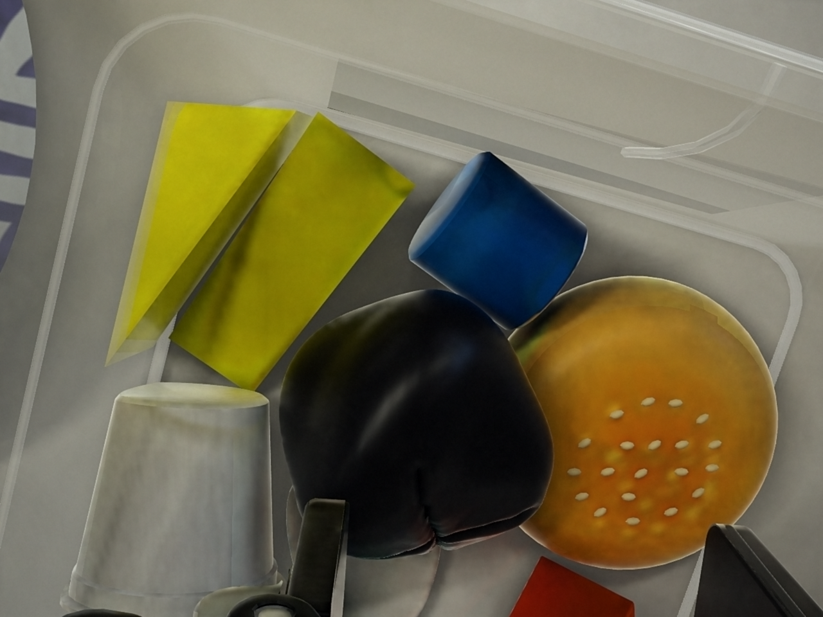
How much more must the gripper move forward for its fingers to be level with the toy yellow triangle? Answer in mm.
38
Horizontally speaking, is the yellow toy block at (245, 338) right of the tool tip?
No
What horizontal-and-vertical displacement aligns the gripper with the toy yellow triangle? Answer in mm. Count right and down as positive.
-58, -60
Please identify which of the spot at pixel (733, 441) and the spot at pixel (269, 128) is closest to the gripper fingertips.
spot at pixel (733, 441)
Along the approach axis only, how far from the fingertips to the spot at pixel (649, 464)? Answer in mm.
45
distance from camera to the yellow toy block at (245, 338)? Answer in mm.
216
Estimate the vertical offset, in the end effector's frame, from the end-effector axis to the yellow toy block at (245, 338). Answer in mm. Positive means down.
-26
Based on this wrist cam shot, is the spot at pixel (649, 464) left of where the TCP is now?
No
